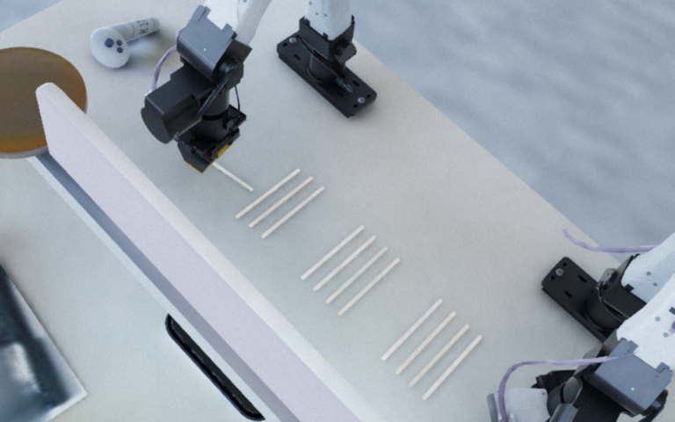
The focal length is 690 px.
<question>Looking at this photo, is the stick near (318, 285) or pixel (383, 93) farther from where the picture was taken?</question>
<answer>pixel (383, 93)</answer>
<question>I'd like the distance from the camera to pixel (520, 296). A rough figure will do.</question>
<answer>44 inches</answer>
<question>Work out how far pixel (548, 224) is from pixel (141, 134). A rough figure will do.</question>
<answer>28 inches</answer>
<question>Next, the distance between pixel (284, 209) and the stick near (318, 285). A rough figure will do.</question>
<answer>6 inches</answer>
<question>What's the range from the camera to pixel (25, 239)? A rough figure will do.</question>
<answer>41 inches</answer>
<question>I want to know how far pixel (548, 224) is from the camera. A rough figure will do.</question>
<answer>47 inches</answer>
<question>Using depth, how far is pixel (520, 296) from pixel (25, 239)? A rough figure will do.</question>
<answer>30 inches</answer>
